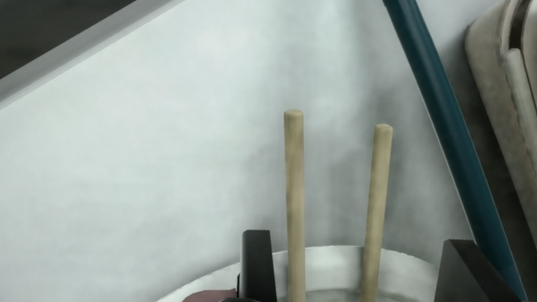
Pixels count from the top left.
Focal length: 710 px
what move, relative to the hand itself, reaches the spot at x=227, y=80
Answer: 31 millimeters left, then 35 millimeters up, then 53 millimeters forward.
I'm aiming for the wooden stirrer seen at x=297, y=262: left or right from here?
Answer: Left.
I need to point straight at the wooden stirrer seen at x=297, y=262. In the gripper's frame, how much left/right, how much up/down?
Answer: 11 millimeters left, then 12 millimeters down.
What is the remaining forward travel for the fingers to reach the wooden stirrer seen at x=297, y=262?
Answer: About 27 millimeters.
